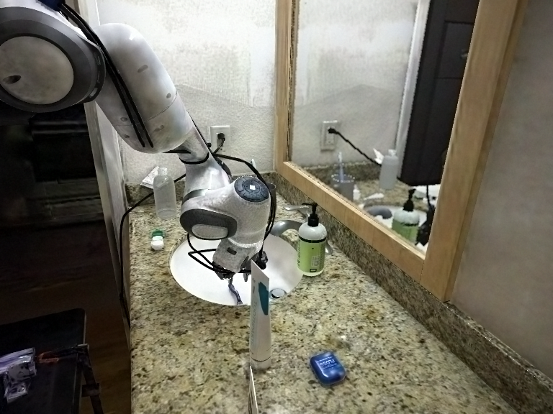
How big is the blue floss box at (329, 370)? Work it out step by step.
Real size ≈ 5.3 cm
Opposite edges: (320, 354), (336, 382)
Apparent size = √((336 − 320)² + (382 − 354)²) = 32 px
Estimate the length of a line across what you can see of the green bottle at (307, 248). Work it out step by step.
Real size ≈ 6.6 cm
Opposite edges: (297, 248), (325, 249)
Apparent size = √((325 − 297)² + (249 − 248)²) = 28 px
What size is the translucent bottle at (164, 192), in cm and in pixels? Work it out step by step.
Real size ≈ 14.3 cm
Opposite edges: (162, 174), (167, 218)
Apparent size = √((167 − 162)² + (218 − 174)²) = 44 px
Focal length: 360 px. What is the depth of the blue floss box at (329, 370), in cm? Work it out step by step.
Depth = focal length × real size / apparent size = 360 × 5.3 / 32 = 59.6 cm
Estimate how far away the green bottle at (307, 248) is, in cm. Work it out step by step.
Depth = focal length × real size / apparent size = 360 × 6.6 / 28 = 84.9 cm
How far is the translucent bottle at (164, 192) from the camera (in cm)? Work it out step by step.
Depth = focal length × real size / apparent size = 360 × 14.3 / 44 = 117.0 cm
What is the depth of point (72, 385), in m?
0.69
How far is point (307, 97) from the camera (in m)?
1.10
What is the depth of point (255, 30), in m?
1.19
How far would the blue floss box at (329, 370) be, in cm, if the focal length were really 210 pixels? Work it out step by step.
Depth = focal length × real size / apparent size = 210 × 5.3 / 32 = 34.8 cm
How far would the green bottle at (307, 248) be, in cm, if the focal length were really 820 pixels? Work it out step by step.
Depth = focal length × real size / apparent size = 820 × 6.6 / 28 = 193.3 cm
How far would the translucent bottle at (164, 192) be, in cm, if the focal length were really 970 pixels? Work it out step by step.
Depth = focal length × real size / apparent size = 970 × 14.3 / 44 = 315.2 cm
